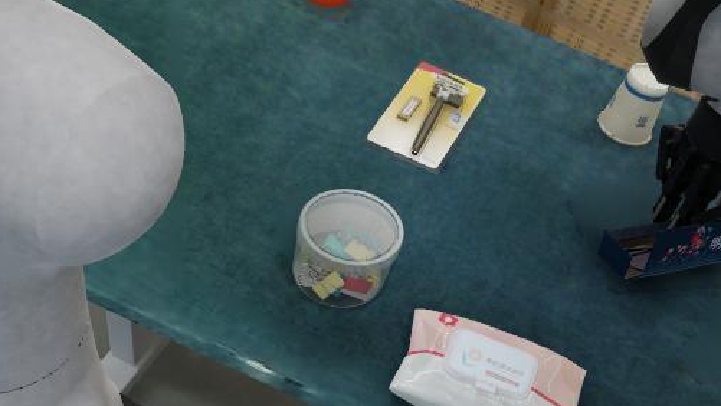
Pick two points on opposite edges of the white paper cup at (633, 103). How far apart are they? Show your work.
Real span: about 6.2 cm
Edges: (616, 91), (656, 119)
Apparent span = sqrt((656 - 616)^2 + (119 - 91)^2) = 49 px
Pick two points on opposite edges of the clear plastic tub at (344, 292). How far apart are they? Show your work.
Real span: about 8.7 cm
Edges: (292, 266), (379, 291)
Apparent span = sqrt((379 - 292)^2 + (291 - 266)^2) = 91 px
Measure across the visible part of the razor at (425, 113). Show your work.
Real span: about 10.2 cm
Edges: (394, 94), (461, 136)
Apparent span = sqrt((461 - 394)^2 + (136 - 94)^2) = 79 px
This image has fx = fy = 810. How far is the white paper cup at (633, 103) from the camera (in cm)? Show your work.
Distance = focal length * real span / apparent span = 810 * 6.2 / 49 = 102.5 cm
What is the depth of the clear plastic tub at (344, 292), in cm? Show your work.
Distance = focal length * real span / apparent span = 810 * 8.7 / 91 = 77.4 cm
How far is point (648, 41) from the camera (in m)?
0.64
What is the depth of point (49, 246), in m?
0.34
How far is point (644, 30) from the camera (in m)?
0.65
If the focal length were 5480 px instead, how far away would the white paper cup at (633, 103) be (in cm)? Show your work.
Distance = focal length * real span / apparent span = 5480 * 6.2 / 49 = 693.4 cm
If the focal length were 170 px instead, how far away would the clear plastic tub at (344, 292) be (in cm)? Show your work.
Distance = focal length * real span / apparent span = 170 * 8.7 / 91 = 16.3 cm
